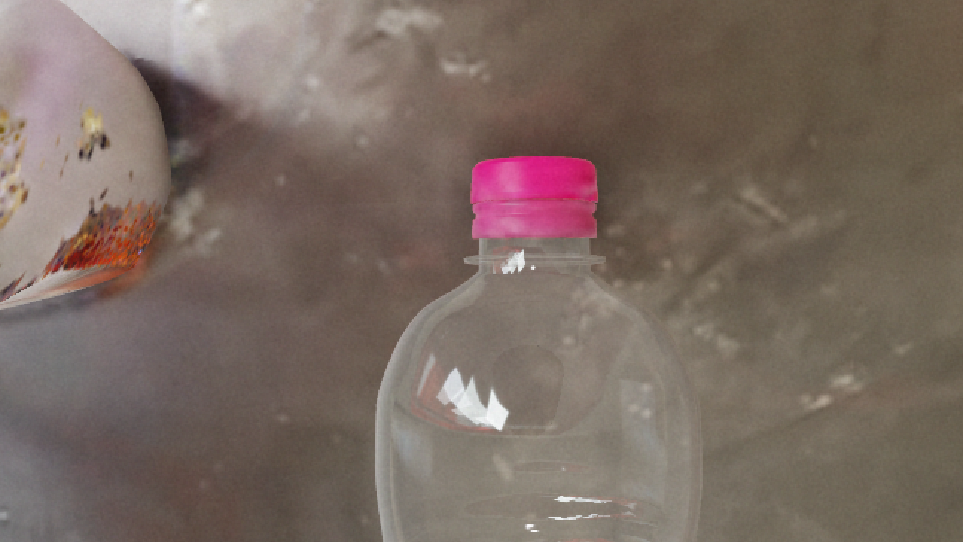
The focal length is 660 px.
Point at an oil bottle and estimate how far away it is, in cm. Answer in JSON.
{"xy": [494, 487], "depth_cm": 11.5}
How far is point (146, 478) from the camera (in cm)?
18.6
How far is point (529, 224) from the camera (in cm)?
13.6
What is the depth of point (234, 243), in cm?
18.1
